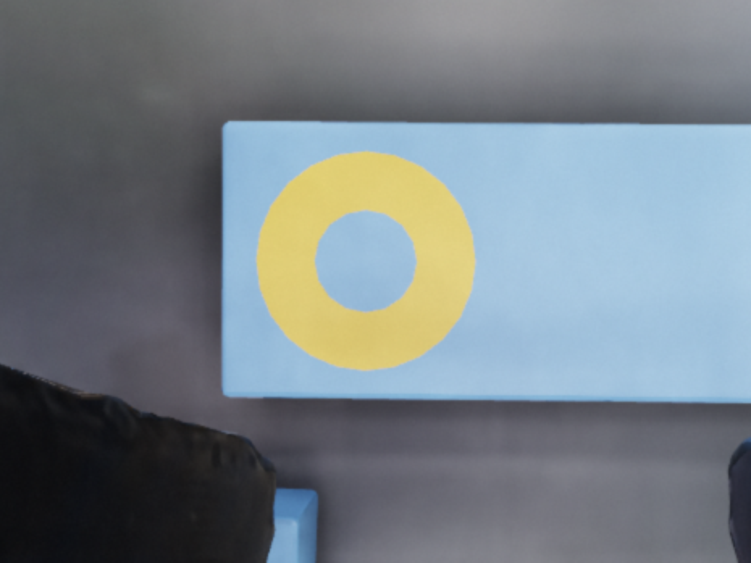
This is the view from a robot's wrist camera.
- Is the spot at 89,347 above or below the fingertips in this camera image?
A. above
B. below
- A.
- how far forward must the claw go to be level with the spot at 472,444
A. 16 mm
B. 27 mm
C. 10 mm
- B.
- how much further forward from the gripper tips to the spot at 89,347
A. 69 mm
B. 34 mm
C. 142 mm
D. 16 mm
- B.
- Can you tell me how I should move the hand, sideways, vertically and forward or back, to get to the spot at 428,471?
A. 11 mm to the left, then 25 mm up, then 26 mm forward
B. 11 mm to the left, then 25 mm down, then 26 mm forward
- B.
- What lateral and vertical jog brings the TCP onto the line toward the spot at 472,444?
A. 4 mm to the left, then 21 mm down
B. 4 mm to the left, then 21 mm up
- A.
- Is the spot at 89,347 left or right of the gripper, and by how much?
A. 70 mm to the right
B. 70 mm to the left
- B.
